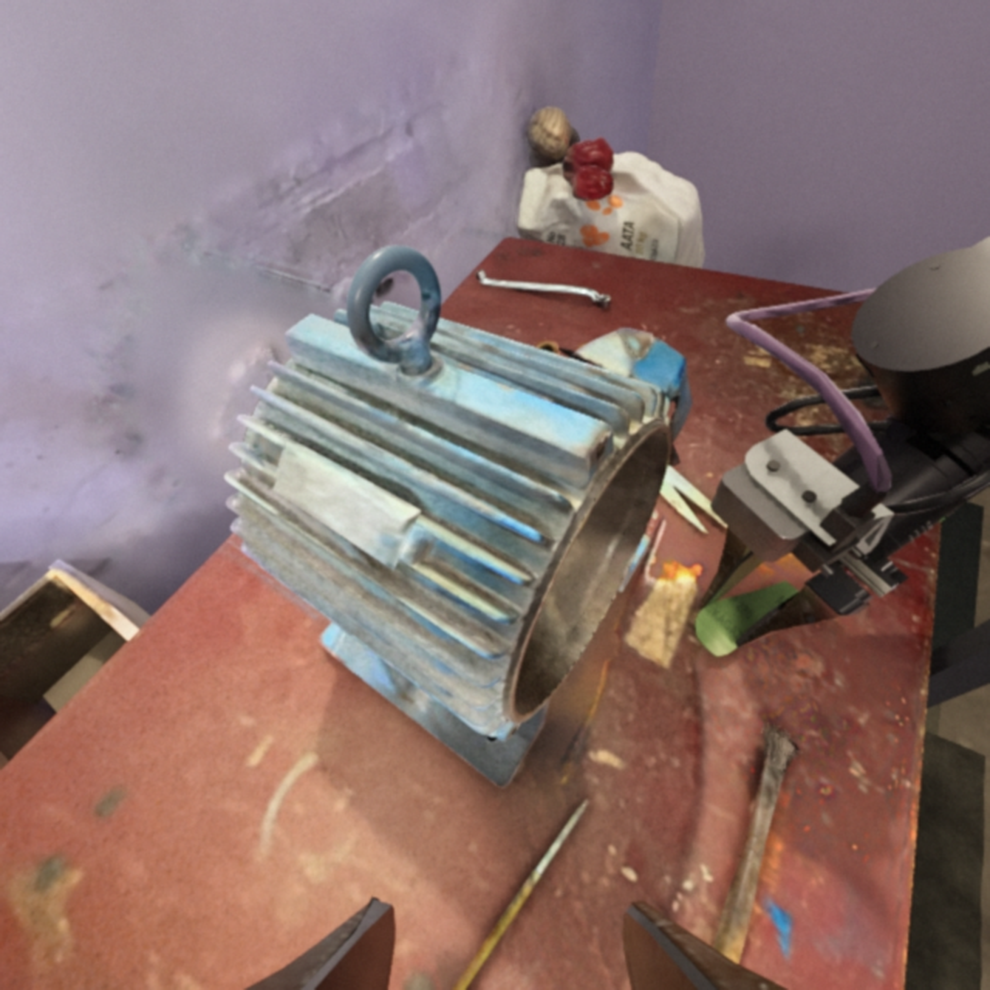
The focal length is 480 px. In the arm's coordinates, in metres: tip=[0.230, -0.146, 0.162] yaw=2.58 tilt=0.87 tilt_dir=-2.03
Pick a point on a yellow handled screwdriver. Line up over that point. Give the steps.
Yellow handled screwdriver: pixel (491, 938)
Going straight down, the gripper lands at: (548, 868)
Offset right in the image ≈ -0.033 m
Offset up in the image ≈ -0.030 m
Image right, in the arm's axes = (cos(yaw), sin(yaw)) = (cos(2.58), sin(2.58)) = (-0.846, 0.533)
Image up, in the arm's axes = (-sin(yaw), cos(yaw)) = (-0.533, -0.846)
Move = offset right × image right + offset up × image up = -0.033 × (-0.846, 0.533) + (-0.030) × (-0.533, -0.846) = (0.044, 0.008) m
Target = tip + move = (0.230, -0.146) + (0.044, 0.008) = (0.274, -0.138) m
Distance to move = √(0.044² + 0.008²) = 0.045 m
Lined up before the move (within 0.02 m)? 0.045 ≥ 0.02, so no
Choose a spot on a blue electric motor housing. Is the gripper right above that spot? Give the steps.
Blue electric motor housing: pixel (410, 537)
Going straight down, the gripper lands at: (548, 868)
Offset right in the image ≈ -0.039 m
Offset up in the image ≈ 0.108 m
Image right, in the arm's axes = (cos(yaw), sin(yaw)) = (cos(2.58), sin(2.58)) = (-0.846, 0.533)
Image up, in the arm's axes = (-sin(yaw), cos(yaw)) = (-0.533, -0.846)
Move = offset right × image right + offset up × image up = -0.039 × (-0.846, 0.533) + 0.108 × (-0.533, -0.846) = (-0.025, -0.112) m
Target = tip + move = (0.230, -0.146) + (-0.025, -0.112) = (0.205, -0.258) m
Distance to move = √((-0.025)² + (-0.112)²) = 0.115 m
Lined up (within 0.02 m)? 0.115 ≥ 0.02, so no
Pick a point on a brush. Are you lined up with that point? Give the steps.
Brush: pixel (737, 893)
Going straight down, the gripper lands at: (548, 868)
Offset right in the image ≈ 0.103 m
Offset up in the image ≈ -0.011 m
Image right, in the arm's axes = (cos(yaw), sin(yaw)) = (cos(2.58), sin(2.58)) = (-0.846, 0.533)
Image up, in the arm's axes = (-sin(yaw), cos(yaw)) = (-0.533, -0.846)
Move = offset right × image right + offset up × image up = 0.103 × (-0.846, 0.533) + (-0.011) × (-0.533, -0.846) = (-0.081, 0.064) m
Target = tip + move = (0.230, -0.146) + (-0.081, 0.064) = (0.149, -0.082) m
Distance to move = √((-0.081)² + 0.064²) = 0.103 m
Lined up (within 0.02 m)? 0.103 ≥ 0.02, so no
